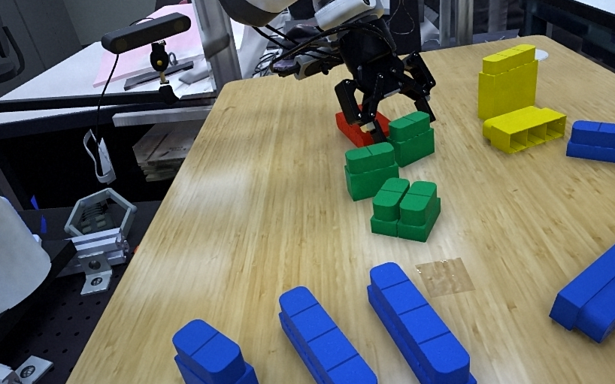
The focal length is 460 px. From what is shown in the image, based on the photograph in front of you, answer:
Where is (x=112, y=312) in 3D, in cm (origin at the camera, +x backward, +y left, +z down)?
(-49.0, 20.3, 12.6)

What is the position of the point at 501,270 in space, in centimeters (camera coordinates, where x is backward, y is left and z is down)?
(-44.8, -18.8, 7.6)

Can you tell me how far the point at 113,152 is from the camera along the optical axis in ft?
5.261

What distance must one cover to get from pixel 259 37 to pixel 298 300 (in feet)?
5.244

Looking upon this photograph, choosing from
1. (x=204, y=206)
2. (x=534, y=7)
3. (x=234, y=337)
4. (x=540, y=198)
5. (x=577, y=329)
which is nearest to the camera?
(x=577, y=329)

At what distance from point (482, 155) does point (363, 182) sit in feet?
0.612

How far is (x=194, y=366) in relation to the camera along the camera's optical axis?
35.1cm

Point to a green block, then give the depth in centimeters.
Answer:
(416,212), 48.7 centimeters

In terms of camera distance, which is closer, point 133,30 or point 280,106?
point 133,30

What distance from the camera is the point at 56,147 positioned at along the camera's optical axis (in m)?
1.599

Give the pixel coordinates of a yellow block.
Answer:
[519, 125]

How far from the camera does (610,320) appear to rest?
0.349 meters

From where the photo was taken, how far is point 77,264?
2.174 feet

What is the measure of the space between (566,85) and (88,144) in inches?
56.54

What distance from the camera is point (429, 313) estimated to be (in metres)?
0.367

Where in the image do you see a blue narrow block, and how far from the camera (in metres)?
[592, 134], 0.570 metres

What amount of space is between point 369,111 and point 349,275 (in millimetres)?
250

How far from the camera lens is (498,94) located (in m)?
0.698

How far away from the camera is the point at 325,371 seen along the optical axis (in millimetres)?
338

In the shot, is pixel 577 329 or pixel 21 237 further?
pixel 21 237
